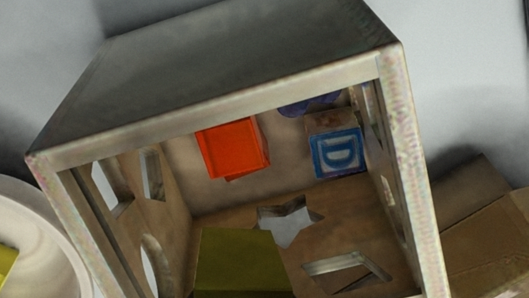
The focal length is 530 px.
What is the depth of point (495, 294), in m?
0.286
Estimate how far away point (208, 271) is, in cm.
14.8
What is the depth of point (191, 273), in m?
0.311
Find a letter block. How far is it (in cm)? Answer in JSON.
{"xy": [327, 137], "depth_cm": 29.8}
